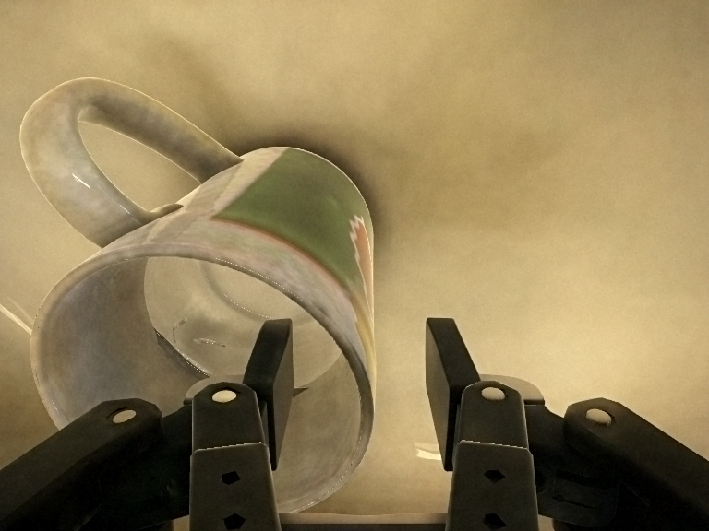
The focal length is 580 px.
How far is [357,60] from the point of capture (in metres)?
0.211

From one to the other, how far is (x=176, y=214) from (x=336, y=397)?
0.257 feet

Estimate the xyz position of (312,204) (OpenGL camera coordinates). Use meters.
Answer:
(-0.013, 0.019, -0.179)

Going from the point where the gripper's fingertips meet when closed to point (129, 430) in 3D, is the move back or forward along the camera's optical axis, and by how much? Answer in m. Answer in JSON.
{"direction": "back", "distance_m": 0.058}

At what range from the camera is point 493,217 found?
22.9 cm

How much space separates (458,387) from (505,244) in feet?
0.404

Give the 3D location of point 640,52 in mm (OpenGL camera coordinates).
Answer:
(94, 70, -189)

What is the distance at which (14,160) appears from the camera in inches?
9.22

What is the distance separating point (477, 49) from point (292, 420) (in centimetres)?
14.4

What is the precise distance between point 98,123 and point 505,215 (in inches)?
5.84

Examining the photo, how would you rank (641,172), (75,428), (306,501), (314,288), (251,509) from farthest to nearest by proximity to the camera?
(641,172) > (306,501) > (314,288) > (75,428) > (251,509)

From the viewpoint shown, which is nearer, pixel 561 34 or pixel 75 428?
pixel 75 428

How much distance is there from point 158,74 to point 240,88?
32 mm

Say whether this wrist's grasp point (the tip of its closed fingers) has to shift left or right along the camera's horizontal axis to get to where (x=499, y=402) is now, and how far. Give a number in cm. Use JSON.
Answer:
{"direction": "right", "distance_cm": 2.6}

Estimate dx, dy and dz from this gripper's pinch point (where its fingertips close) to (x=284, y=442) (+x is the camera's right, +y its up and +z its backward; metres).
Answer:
(-0.024, -0.035, -0.031)

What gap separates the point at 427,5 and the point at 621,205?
0.331 ft

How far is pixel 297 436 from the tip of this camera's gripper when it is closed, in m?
0.049

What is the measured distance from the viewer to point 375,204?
0.234 meters

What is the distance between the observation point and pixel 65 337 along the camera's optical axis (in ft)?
0.532

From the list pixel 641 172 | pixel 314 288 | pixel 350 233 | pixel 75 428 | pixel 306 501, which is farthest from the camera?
pixel 641 172

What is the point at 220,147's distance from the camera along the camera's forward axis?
0.199 m

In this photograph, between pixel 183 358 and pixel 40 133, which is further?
pixel 183 358

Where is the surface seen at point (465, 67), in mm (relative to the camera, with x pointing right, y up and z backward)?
(40, 71, -206)

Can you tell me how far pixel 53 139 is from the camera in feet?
0.450

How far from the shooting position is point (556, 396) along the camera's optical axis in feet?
0.824

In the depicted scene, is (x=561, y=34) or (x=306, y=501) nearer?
(x=306, y=501)

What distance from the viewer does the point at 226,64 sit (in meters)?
0.217
